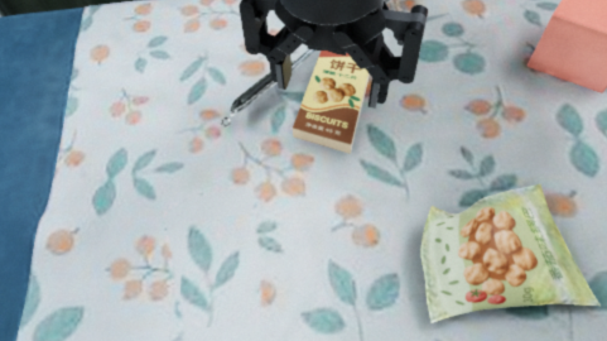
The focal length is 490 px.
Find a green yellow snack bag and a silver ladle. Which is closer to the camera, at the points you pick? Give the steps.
Green yellow snack bag: at (520, 236), depth ≈ 36.4 cm
Silver ladle: at (259, 91), depth ≈ 47.2 cm
Compare the depths: 36.4 < 47.2
Closer: green yellow snack bag
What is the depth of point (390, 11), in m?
0.347
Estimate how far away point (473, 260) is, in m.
0.359
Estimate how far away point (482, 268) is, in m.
0.356
